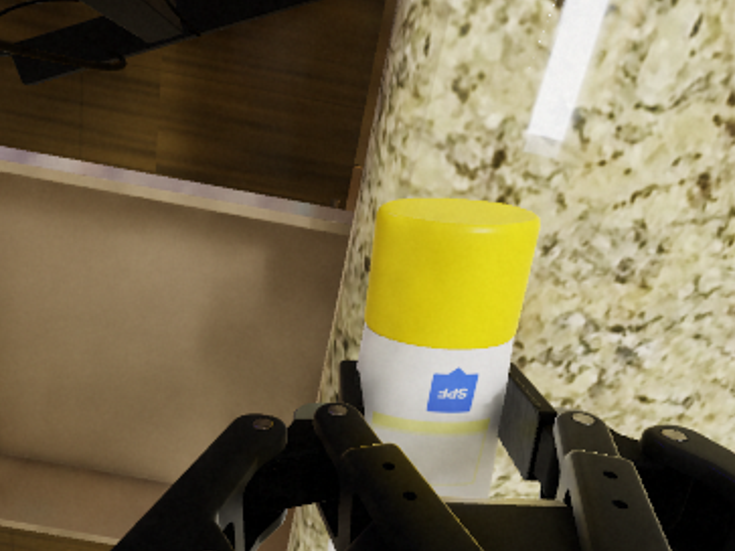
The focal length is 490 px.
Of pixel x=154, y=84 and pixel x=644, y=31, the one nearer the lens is pixel x=644, y=31.
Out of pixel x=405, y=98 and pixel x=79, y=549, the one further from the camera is pixel x=79, y=549.
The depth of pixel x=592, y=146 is 8.2in.
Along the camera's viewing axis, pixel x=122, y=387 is 14.2in out.
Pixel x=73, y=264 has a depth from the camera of 13.3in.
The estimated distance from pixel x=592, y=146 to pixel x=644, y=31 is 1.6in.
